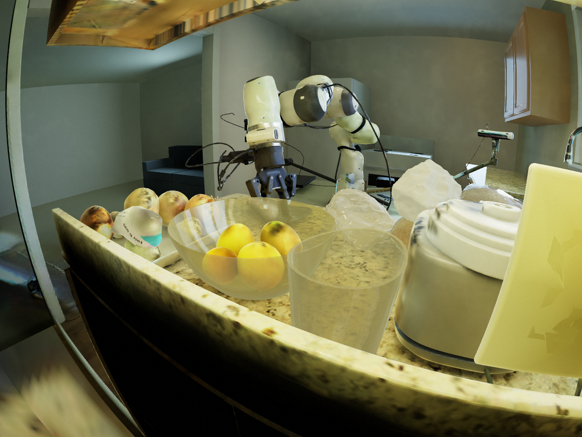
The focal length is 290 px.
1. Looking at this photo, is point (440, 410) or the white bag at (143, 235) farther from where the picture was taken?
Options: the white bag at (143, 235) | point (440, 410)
the white bag at (143, 235)
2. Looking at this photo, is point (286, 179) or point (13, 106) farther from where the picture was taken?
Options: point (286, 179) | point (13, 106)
point (13, 106)
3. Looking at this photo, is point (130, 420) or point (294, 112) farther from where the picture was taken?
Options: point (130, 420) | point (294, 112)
point (130, 420)
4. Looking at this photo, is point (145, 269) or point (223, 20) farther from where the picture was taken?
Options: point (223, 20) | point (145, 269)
point (223, 20)
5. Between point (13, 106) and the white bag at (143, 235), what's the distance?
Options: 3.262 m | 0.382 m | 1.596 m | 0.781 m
1.596 m
